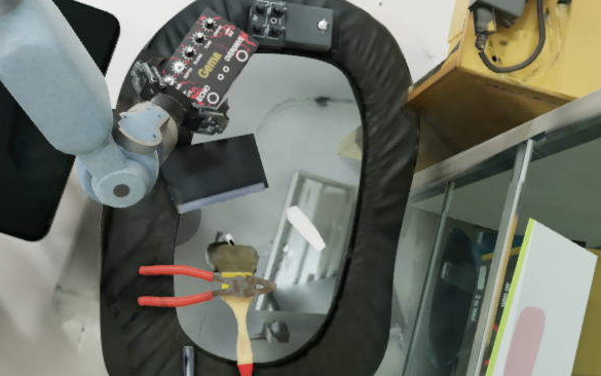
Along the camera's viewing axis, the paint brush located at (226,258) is 1.33 meters out.
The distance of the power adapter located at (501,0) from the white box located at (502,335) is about 0.39 meters.
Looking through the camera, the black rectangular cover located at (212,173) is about 1.34 meters away.
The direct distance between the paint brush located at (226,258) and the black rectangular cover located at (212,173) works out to 0.13 meters.
